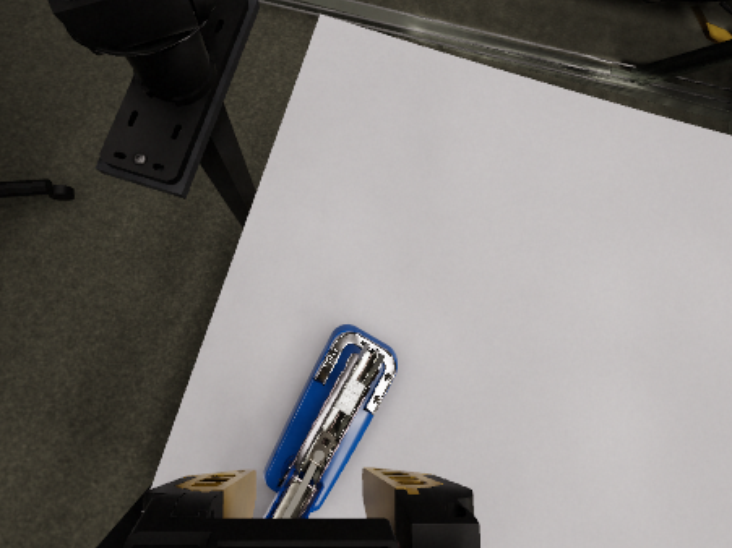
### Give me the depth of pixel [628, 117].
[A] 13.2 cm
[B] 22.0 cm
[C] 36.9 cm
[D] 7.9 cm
C

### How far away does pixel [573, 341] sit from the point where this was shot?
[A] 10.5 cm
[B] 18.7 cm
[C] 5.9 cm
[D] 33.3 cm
D

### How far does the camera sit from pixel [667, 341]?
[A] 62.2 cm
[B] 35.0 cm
B

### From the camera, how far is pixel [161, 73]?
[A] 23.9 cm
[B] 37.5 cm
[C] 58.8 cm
A

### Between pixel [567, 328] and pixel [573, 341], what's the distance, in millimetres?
11 mm

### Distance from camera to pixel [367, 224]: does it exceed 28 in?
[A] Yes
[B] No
B

